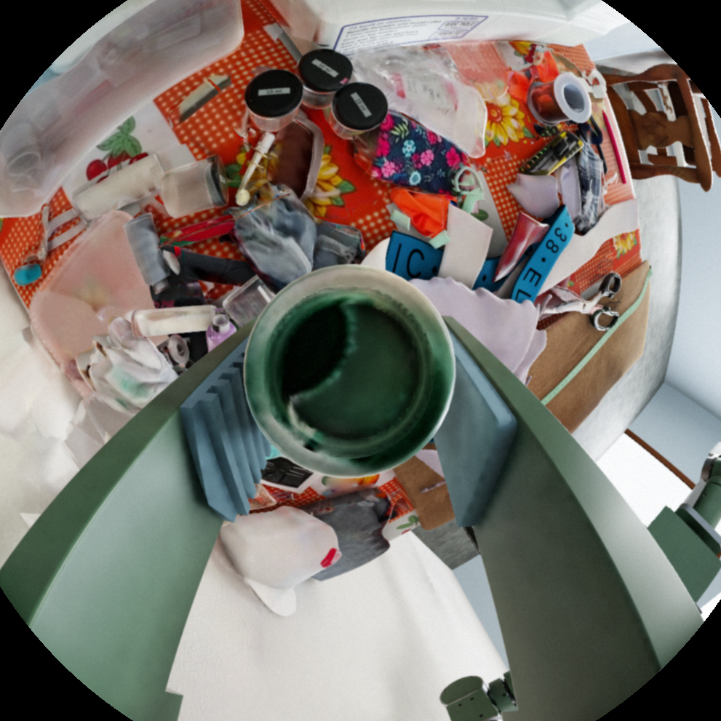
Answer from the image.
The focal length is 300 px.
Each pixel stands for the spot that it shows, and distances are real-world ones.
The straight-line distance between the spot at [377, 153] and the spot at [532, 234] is 16.5 cm.
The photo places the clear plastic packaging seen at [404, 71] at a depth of 16.2 cm.
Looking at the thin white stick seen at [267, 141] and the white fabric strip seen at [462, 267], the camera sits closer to the thin white stick.
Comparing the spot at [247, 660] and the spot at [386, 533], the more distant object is the spot at [386, 533].
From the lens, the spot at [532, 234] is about 23.6 cm away.
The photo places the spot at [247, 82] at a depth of 15.6 cm.
